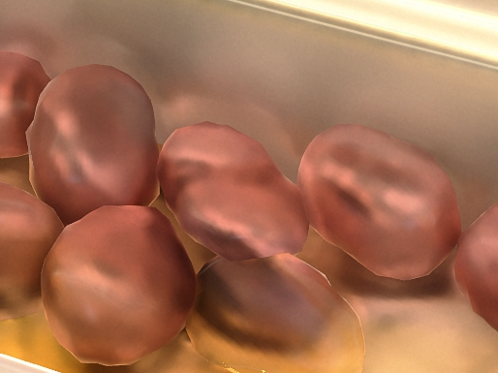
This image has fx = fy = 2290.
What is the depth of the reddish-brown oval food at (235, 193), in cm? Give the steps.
True size ≈ 3.5 cm
Edge pixels: (188, 235), (273, 160)
Size in the image = √((273 - 188)² + (235 - 160)²) = 113 px
Depth = focal length × true size / size in the image = 2290 × 3.5 / 113 = 70.9 cm
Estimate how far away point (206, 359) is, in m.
0.67
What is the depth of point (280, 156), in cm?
71.8
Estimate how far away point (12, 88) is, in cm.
71.5
